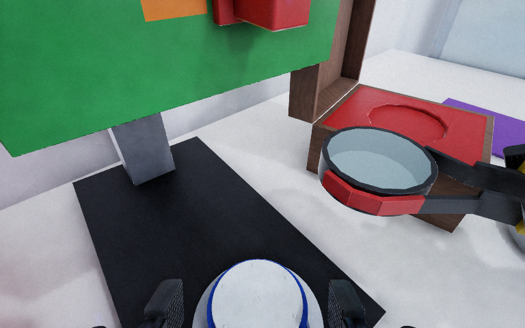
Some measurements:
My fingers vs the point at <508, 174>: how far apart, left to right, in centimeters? I'd say 11.2 centimetres right.
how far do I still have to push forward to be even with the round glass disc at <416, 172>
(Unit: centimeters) 2.4 centimetres along the approach axis.
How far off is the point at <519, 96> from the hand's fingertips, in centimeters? 44.3 centimetres from the fingertips.
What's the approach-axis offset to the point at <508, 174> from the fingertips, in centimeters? About 2.0 centimetres along the axis.
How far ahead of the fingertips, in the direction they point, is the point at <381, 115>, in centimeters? It's 12.7 centimetres.
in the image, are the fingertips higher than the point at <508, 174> No.
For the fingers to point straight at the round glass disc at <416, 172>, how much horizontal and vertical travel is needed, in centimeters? Shift it 7.3 centimetres right and 4.9 centimetres up.
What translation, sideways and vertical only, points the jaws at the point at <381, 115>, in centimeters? Roughly 10.1 centimetres right and 8.0 centimetres up.
